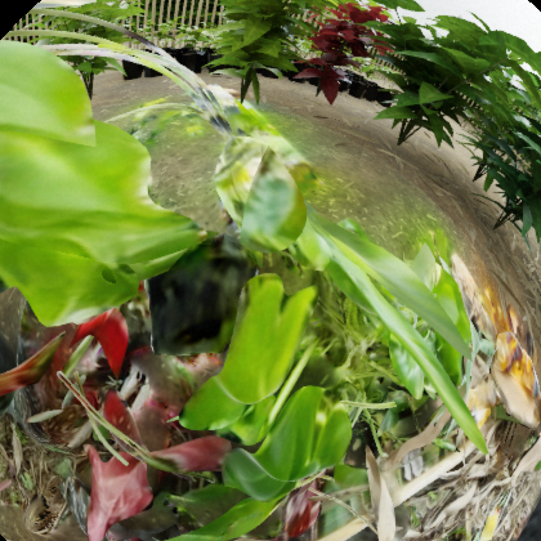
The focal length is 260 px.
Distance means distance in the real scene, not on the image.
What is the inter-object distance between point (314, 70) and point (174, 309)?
1.262m

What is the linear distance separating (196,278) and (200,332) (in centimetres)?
5.9

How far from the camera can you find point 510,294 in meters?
0.439

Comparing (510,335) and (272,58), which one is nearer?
(510,335)

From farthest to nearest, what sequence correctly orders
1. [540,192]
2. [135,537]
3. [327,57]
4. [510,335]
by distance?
[327,57]
[540,192]
[510,335]
[135,537]

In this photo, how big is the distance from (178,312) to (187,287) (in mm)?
29

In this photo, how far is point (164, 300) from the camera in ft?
0.732

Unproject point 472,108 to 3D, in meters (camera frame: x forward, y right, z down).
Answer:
(0.569, 0.666, -0.568)

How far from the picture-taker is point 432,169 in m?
0.795

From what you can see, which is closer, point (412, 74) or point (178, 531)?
point (178, 531)

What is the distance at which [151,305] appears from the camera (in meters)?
0.221

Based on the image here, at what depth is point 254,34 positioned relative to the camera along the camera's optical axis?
437 millimetres

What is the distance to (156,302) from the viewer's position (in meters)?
0.223

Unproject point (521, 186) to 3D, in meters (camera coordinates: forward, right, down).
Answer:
(0.537, 0.816, -0.301)

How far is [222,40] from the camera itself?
507 millimetres

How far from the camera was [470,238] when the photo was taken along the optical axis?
53.6 cm

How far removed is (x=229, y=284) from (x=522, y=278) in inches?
37.22
